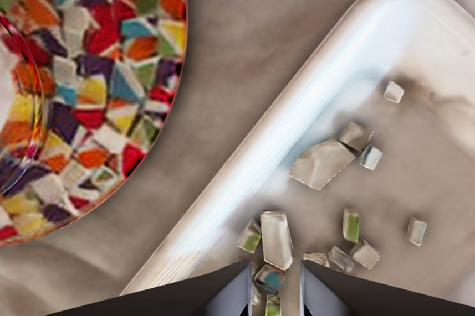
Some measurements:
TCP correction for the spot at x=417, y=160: right: 6 cm; up: 2 cm
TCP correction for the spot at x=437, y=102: right: 7 cm; up: 5 cm
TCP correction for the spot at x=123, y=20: left: 6 cm; up: 8 cm
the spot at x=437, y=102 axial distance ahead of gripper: 6 cm
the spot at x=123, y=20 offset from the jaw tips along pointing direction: 6 cm
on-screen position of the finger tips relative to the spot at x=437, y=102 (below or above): below
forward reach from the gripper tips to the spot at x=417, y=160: 7 cm
